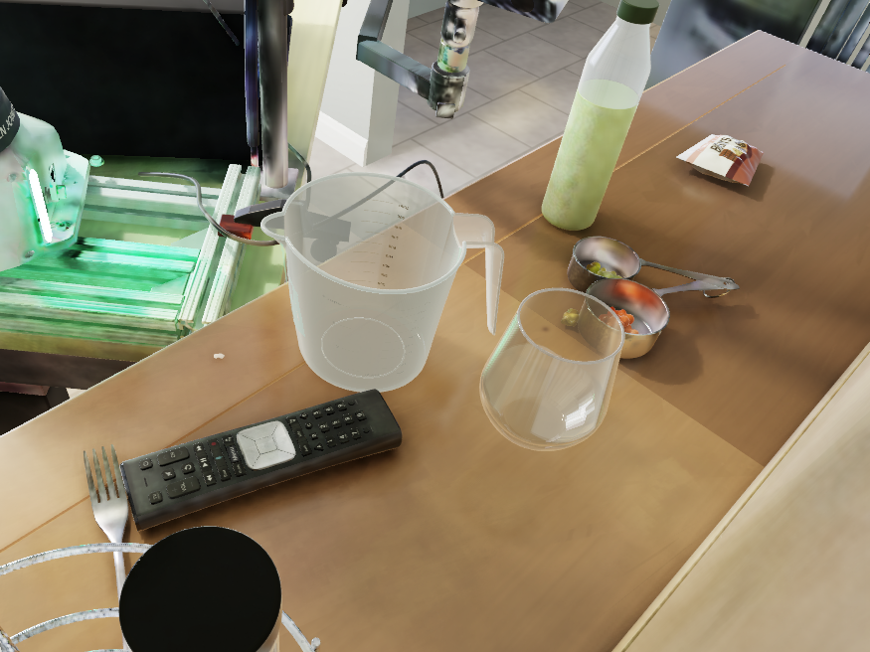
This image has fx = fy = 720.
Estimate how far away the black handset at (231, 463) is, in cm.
49.1
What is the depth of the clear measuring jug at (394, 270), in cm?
51.3
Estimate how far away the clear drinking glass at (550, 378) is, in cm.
49.6
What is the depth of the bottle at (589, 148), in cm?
63.4
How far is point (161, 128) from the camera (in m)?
0.907
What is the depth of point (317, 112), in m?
1.060
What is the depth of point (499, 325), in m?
0.628
